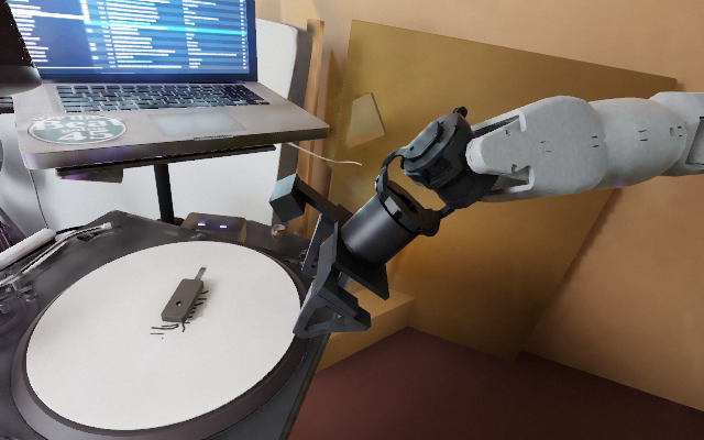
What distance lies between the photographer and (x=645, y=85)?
1068mm

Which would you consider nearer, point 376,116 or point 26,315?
point 26,315

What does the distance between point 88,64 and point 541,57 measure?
3.823ft

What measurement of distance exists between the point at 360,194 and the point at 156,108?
1.072m

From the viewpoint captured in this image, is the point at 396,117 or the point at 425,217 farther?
the point at 396,117

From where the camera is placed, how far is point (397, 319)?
1677 mm

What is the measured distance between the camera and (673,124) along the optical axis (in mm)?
397

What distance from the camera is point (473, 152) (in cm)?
27.8

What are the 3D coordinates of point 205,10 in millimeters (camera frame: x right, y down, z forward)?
(-246, -351, 607)

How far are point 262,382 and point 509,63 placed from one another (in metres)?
1.176

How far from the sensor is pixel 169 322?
436 mm

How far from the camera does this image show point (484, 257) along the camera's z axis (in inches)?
58.32

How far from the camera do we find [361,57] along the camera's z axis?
127.6 cm

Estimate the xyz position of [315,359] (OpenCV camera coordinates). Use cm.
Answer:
(-4.5, 17.0, 44.2)

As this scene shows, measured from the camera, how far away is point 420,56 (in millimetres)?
1216

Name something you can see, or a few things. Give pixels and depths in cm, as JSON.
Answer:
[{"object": "white record", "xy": [108, 377], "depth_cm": 36.8}, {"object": "dark rectangular block", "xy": [183, 293], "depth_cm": 46.6}]

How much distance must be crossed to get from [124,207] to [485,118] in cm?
145.7

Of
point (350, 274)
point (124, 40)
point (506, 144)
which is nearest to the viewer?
point (506, 144)
